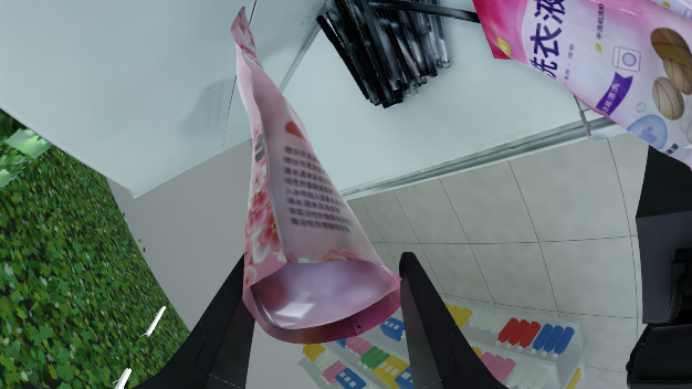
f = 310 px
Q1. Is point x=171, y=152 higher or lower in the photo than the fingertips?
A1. higher

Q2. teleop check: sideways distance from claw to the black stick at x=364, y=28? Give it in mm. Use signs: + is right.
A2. +33

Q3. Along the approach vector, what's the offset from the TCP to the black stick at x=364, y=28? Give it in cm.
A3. 30.9

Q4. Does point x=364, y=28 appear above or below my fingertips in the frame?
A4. above

